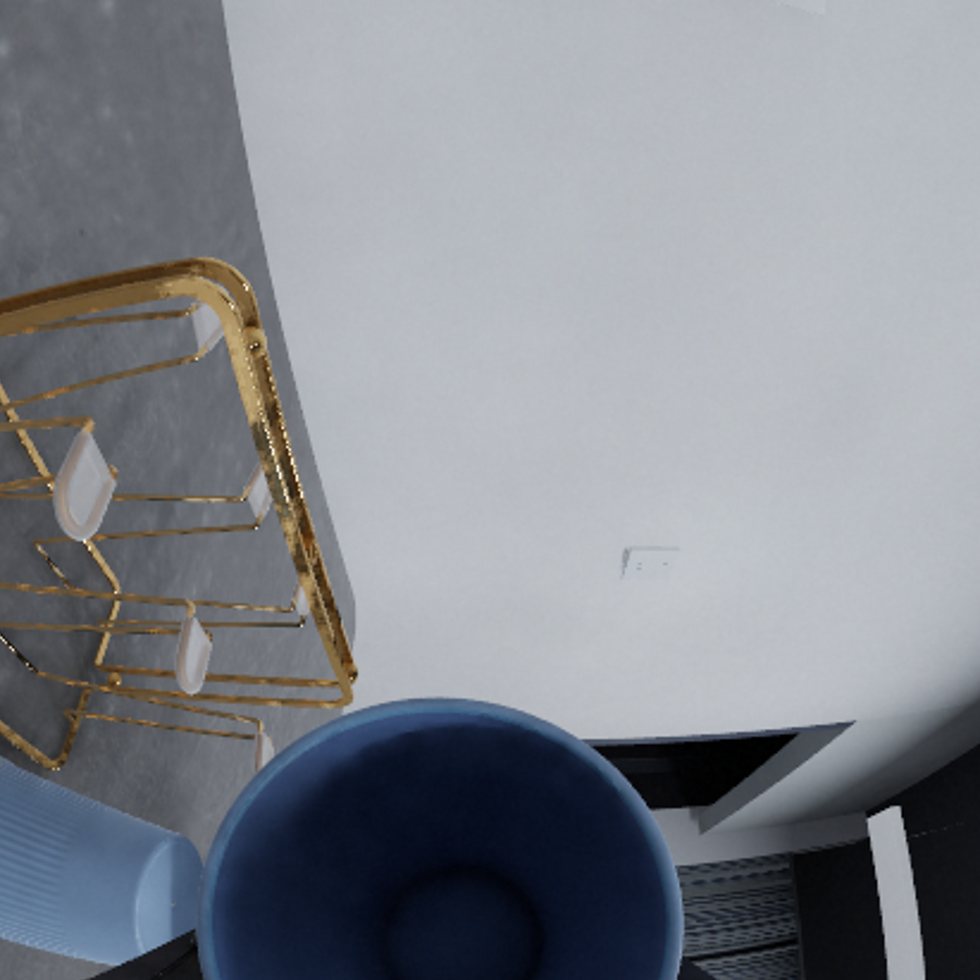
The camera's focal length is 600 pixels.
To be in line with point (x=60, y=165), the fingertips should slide 9 inches left.
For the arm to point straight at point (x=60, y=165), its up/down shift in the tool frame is 12 inches up.
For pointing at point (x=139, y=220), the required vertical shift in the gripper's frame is up.
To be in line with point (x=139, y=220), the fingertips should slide 9 inches left.
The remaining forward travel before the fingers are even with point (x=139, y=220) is 9 inches.
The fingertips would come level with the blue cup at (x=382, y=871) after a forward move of 2 inches.
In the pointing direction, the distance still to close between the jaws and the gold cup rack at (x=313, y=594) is 5 inches.
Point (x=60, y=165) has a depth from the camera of 9 inches.
